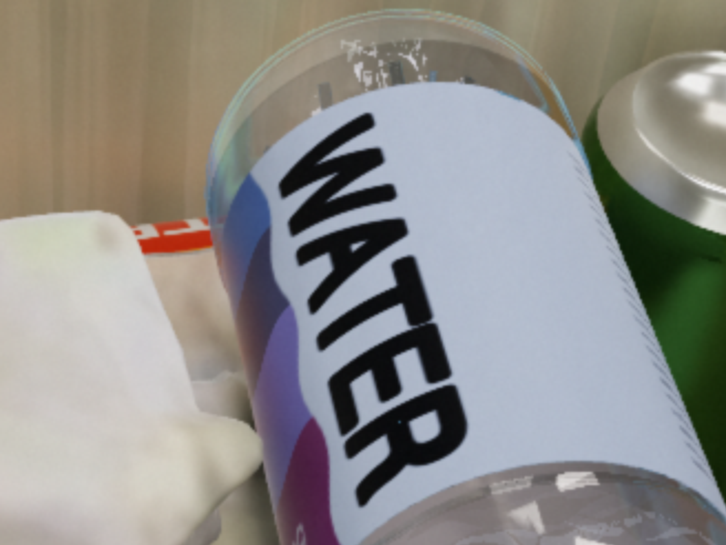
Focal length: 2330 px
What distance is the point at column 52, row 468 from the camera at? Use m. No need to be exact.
approx. 0.32 metres

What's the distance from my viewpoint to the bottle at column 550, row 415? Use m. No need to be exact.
approx. 0.32 metres

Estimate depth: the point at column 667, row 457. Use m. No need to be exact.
approx. 0.32 metres

